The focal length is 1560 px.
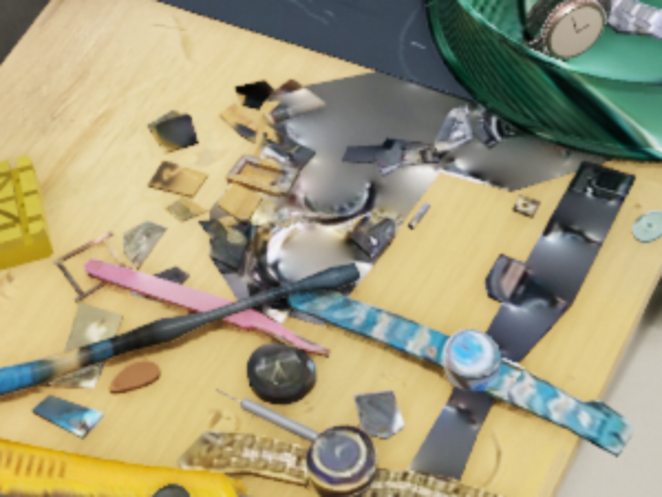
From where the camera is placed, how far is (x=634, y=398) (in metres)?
1.037

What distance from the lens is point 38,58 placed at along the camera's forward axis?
93.6cm

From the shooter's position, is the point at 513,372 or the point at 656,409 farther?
the point at 656,409

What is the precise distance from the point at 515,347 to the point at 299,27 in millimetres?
264

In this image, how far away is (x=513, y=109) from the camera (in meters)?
0.857

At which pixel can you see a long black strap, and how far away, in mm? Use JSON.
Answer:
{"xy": [581, 228], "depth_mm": 808}

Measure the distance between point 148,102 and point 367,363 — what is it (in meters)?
0.229

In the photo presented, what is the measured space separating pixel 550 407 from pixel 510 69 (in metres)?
0.197

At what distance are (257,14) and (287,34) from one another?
2.7cm

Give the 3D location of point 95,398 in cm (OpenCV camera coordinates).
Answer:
(-11.8, 7.5, 77.5)

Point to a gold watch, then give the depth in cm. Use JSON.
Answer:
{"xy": [347, 462], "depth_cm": 72.1}

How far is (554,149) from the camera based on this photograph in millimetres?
846

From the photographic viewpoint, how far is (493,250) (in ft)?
2.654

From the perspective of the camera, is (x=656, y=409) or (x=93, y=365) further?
(x=656, y=409)

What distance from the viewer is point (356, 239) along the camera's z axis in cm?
81.5

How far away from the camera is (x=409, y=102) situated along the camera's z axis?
879 mm

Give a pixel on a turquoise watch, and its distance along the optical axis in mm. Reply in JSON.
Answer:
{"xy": [495, 378], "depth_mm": 748}

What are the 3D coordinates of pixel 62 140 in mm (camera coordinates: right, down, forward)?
(-154, -62, 890)

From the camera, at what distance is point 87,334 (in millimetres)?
798
